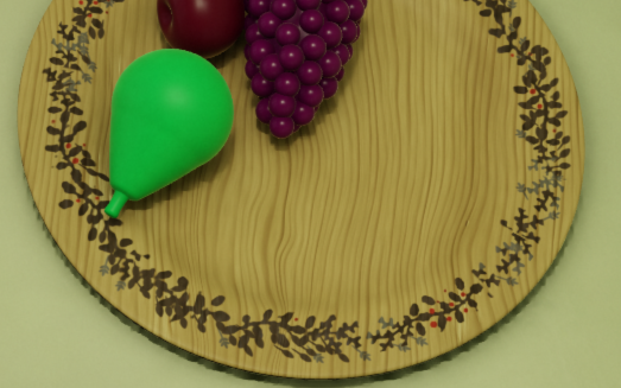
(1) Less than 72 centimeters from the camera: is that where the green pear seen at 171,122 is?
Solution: No
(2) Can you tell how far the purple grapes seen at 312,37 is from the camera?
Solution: 169 centimeters
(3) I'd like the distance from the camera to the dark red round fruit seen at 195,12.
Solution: 169 centimeters
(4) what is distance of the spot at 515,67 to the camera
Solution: 174 centimeters
